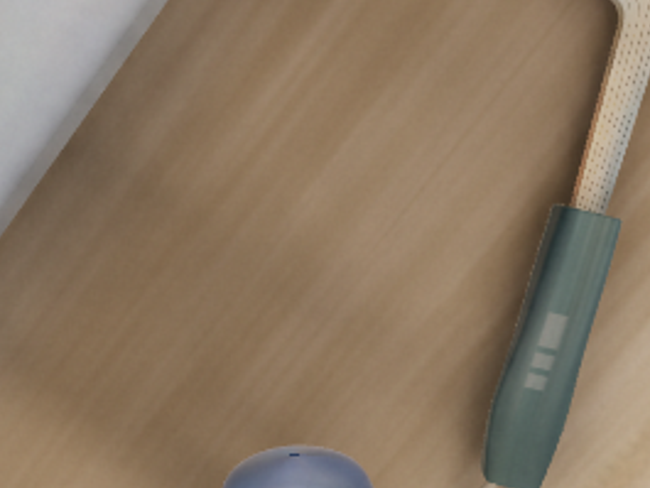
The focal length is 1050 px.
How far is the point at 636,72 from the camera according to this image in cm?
20.8

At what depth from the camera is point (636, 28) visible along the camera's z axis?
0.681ft

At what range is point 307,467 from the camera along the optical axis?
138 mm

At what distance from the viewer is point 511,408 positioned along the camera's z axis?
213mm

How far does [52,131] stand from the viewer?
0.13 meters
